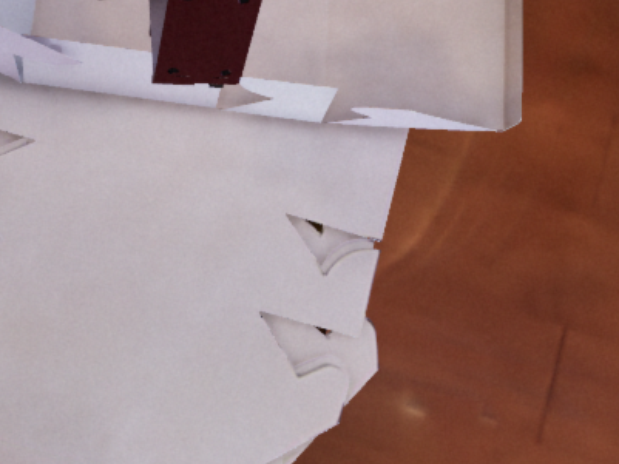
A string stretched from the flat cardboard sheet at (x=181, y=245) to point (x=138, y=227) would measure 28 mm.
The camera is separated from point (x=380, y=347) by 1723 mm.
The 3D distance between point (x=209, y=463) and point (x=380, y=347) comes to 869 mm.
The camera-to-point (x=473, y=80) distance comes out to 965 mm.
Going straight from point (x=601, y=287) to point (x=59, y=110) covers 1013 mm.
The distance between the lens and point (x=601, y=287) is 1797 mm.
